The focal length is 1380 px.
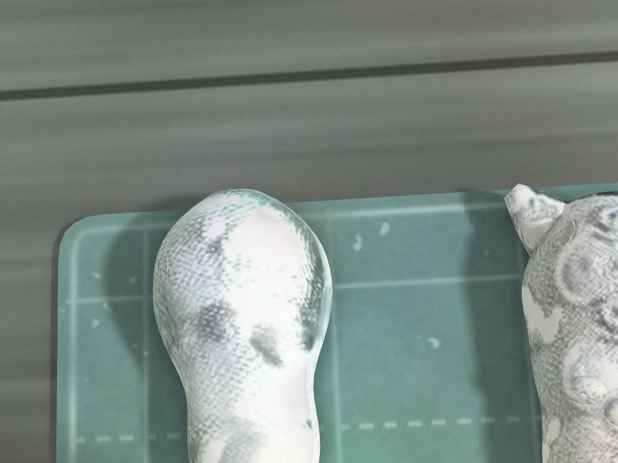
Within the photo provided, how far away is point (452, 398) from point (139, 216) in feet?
0.32

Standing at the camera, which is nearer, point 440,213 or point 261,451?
point 261,451

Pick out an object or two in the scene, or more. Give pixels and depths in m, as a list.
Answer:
- white plaster figurine (250,269): 0.334 m

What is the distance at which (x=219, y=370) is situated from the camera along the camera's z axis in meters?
0.33

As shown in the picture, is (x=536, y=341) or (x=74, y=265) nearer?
(x=536, y=341)

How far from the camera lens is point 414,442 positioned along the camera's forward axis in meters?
0.35

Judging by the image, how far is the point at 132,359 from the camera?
363 mm

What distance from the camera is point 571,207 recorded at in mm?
345

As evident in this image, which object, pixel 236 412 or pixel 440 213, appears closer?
pixel 236 412

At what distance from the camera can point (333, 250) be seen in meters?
0.37

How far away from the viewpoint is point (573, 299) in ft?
1.08

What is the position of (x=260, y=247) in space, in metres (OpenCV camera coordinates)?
(-0.012, 0.004, 0.336)

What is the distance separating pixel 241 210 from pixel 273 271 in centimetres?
1.9

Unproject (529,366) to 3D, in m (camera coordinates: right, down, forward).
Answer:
(0.056, 0.035, 0.354)

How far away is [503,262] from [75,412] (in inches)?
4.67

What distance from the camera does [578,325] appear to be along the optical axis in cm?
32.7

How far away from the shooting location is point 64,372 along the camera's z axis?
36.3 cm

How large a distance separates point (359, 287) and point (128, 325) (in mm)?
62
